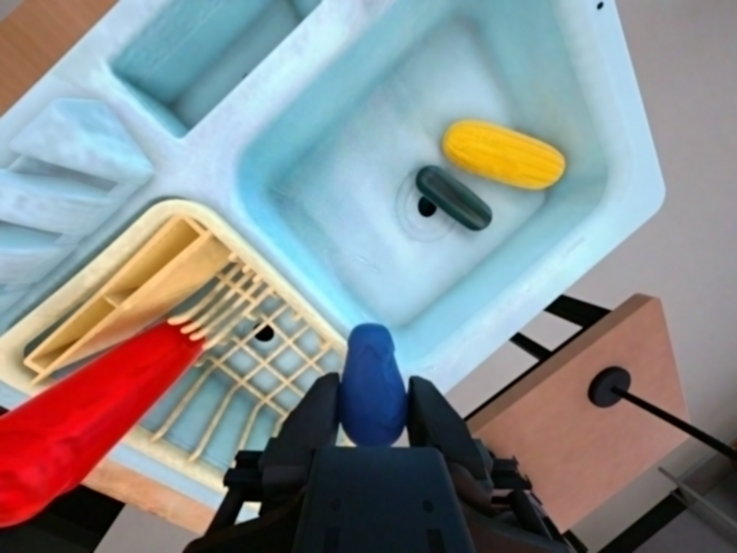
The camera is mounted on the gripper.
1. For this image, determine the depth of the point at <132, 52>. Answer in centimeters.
roughly 9.7 cm
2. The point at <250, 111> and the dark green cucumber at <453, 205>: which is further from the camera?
the dark green cucumber at <453, 205>
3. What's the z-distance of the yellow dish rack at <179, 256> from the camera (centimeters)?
roughly 11.0 cm
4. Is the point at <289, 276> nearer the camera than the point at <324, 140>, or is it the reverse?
the point at <289, 276>
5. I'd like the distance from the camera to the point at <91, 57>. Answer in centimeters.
roughly 9.2 cm
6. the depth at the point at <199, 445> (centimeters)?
roughly 14.4 cm
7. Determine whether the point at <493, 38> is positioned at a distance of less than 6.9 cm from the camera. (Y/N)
N
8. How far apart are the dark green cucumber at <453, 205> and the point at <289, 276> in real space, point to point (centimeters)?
roughly 12.9 cm
